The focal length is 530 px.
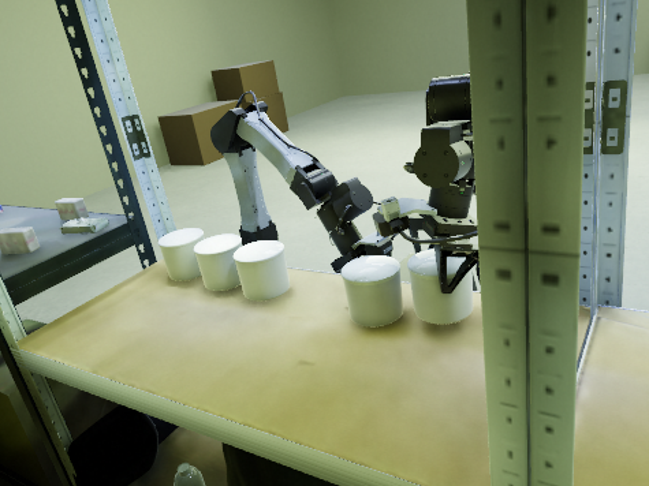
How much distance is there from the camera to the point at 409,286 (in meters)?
0.918

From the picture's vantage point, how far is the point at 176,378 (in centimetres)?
77.3

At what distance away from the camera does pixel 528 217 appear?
36.9 cm

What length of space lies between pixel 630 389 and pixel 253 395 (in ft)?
1.507

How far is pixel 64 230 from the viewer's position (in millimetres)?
1139

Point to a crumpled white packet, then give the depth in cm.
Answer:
(89, 223), 112.9 cm

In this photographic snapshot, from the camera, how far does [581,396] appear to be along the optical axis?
0.601 metres

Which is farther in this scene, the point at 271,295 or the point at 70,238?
the point at 70,238

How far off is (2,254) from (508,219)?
41.73 inches

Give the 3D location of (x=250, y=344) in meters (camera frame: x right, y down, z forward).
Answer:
(-0.114, 0.158, 0.825)

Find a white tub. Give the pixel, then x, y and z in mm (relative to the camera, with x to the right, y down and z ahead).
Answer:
(365,303), at (62, 92, 797)

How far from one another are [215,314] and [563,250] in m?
0.689

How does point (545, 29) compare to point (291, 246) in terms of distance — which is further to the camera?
point (291, 246)

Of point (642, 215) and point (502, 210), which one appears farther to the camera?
point (642, 215)

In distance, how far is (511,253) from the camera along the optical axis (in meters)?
0.375

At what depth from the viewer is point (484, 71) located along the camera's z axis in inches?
13.19

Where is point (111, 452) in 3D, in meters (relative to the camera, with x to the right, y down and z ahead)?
(-0.430, 0.423, 1.079)

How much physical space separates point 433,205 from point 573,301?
0.362 m

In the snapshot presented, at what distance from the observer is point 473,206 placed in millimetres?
2573
